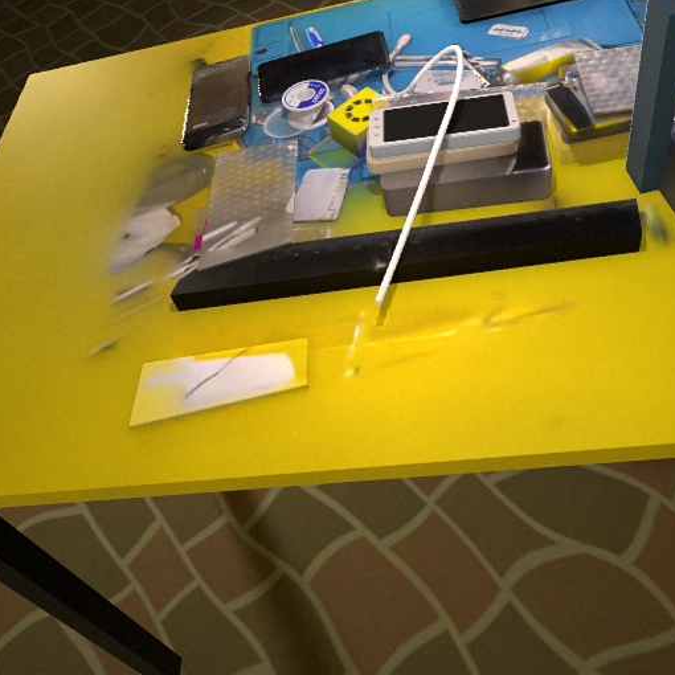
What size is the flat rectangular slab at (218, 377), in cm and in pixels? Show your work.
Physical size ≈ 15.8 cm
Opposite edges: (135, 397), (308, 357)
Size in pixels = √((308 - 135)² + (397 - 357)²) = 178 px
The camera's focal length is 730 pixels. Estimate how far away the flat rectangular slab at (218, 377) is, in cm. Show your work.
Depth = focal length × physical size / size in pixels = 730 × 15.8 / 178 = 64.8 cm
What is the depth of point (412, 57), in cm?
86.8
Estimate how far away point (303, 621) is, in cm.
121.7
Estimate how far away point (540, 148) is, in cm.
66.7
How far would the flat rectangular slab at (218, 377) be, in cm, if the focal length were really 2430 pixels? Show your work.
Depth = focal length × physical size / size in pixels = 2430 × 15.8 / 178 = 215.7 cm
